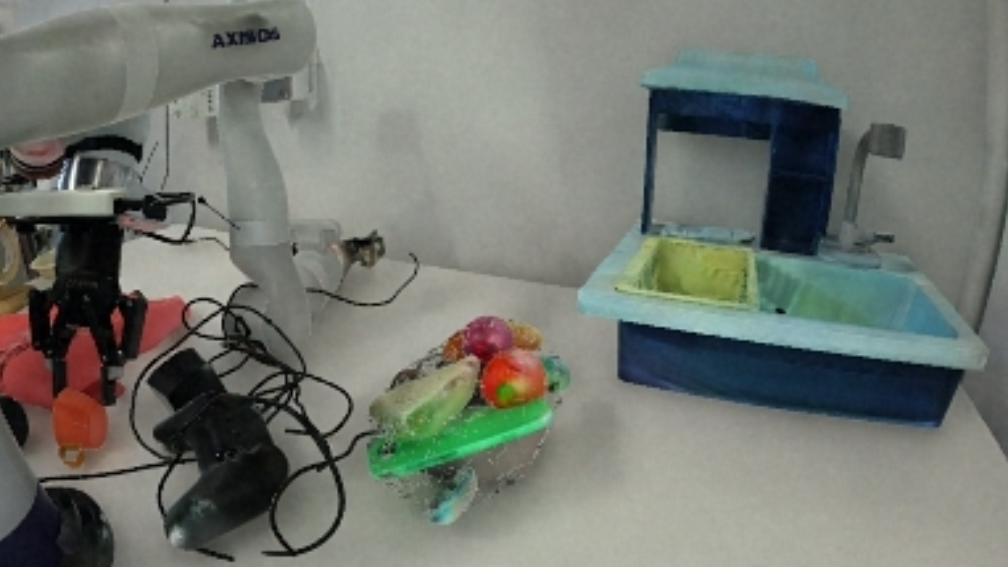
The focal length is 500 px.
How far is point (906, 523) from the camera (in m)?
0.27
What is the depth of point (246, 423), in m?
0.33
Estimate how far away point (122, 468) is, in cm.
29.6
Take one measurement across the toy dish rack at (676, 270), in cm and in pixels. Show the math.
True size ≈ 12.9 cm
Edge pixels: (630, 263), (756, 281)
Size in the image = sqrt((756 - 630)^2 + (281 - 263)^2) = 127 px
